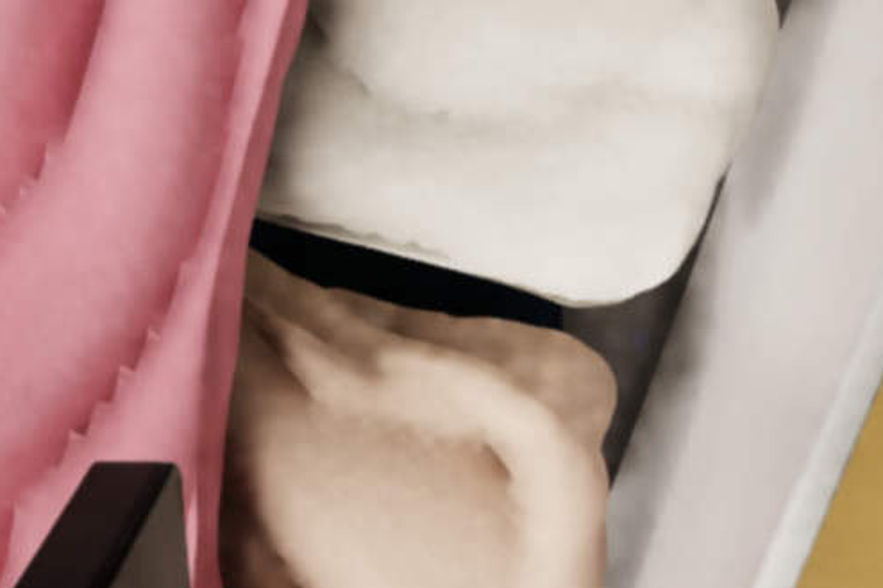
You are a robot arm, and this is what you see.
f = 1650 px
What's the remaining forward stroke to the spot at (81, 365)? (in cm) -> Roughly 10.3 centimeters.
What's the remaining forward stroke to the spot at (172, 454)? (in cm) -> Roughly 10.6 centimeters.
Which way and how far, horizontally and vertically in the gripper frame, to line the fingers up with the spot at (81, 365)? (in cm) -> Left 8.8 centimeters / down 3.5 centimeters.
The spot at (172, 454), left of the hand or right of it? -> Left.
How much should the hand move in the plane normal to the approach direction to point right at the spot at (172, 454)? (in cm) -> Left 7.6 centimeters / down 5.1 centimeters.
